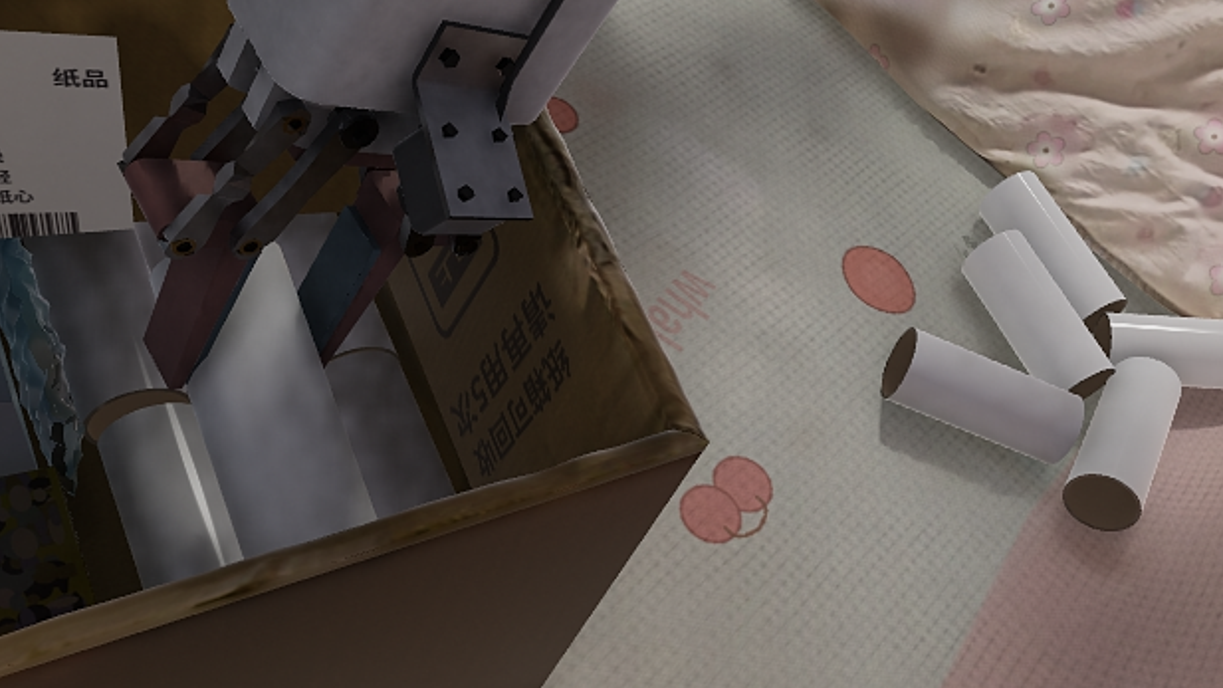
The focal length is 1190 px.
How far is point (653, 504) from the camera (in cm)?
35.7
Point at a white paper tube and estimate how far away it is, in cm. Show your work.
Location: (1138, 431)
Edges: (1088, 429), (1159, 458)
Span in pixels = sqrt((1159 - 1088)**2 + (458 - 429)**2) = 77 px
Real span ~ 3.9 cm
Distance = focal length * real span / span in pixels = 1190 * 3.9 / 77 = 60.3 cm
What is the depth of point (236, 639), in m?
0.289
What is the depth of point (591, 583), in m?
0.393
